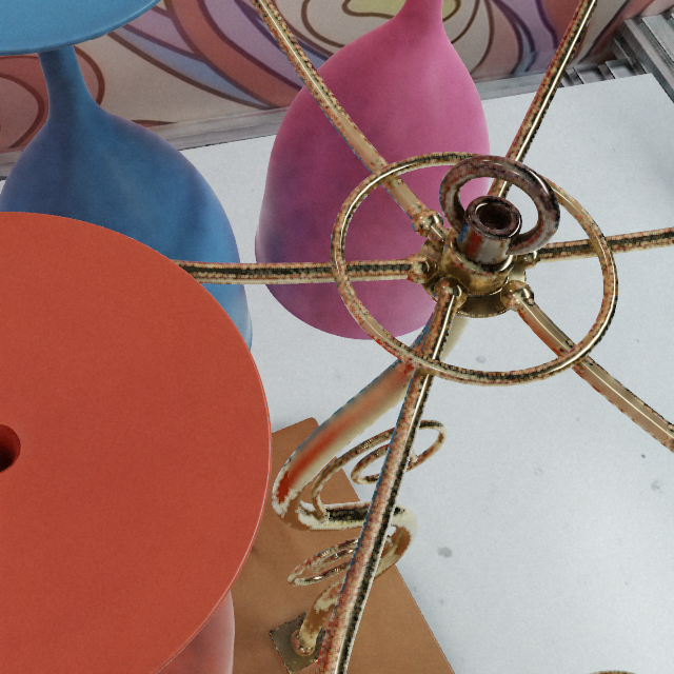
(1) How far back from the lens is the surface at (34, 256)?
Solution: 5.2 inches.
(2) Measure how far the wine glass rack seen at (348, 581) and the surface at (364, 279) are from each other.
Solution: 2.6 inches.
(3) depth of the wine glass rack seen at (348, 581)
Solution: 5.0 inches.
(4) I want to know how far the surface at (494, 397) is from the camera.
Solution: 20.9 inches.
(5) The surface at (364, 279) closer than the surface at (473, 358)? Yes or no?
Solution: Yes.
(6) Camera-to-surface at (110, 3) range?
Solution: 7.1 inches.
(7) Checking: how far is the surface at (470, 493) from my camera right now?
Solution: 19.5 inches.
(8) Depth to the surface at (353, 654), please.
Solution: 16.6 inches.
